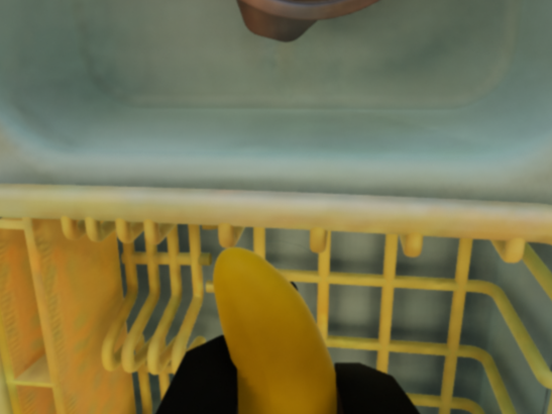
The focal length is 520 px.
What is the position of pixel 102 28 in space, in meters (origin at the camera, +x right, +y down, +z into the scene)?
(-0.063, -0.064, 0.188)

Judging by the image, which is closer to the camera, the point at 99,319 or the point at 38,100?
the point at 38,100

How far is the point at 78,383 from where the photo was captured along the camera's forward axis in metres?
0.175

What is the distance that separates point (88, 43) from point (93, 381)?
12.1cm

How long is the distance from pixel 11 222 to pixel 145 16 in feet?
0.282

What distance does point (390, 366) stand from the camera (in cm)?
21.7

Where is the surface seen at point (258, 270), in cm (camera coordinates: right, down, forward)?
(-0.3, 1.3, 10.5)

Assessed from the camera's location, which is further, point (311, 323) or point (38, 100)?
point (38, 100)

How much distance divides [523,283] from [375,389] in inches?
3.42

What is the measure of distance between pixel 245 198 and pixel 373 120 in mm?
58

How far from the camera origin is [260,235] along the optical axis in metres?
0.194

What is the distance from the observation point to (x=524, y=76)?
160 millimetres

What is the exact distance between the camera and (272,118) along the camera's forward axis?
17.4 cm

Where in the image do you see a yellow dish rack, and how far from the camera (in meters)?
(28, 301), 0.169 meters

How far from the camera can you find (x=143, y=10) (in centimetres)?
18.4

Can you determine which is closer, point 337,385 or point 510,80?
point 337,385

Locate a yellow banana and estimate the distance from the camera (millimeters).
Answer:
(283,354), 102 millimeters

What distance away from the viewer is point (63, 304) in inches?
6.39

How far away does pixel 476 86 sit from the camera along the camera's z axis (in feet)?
0.584
